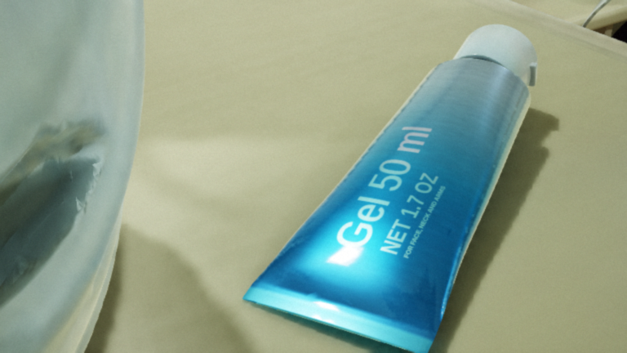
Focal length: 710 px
pixel (63, 106) or the blue tube at (464, 113) in front: Pixel (63, 106)
depth difference (pixel (197, 40) farther than pixel (362, 308)): 7 inches
distance camera to pixel (396, 261): 8 inches
lens-to-pixel (571, 209) distance: 9 inches
pixel (546, 145) compared to pixel (417, 13), nearer: Pixel (546, 145)
3D distance between the blue tube at (464, 113) and pixel (63, 106): 6 inches
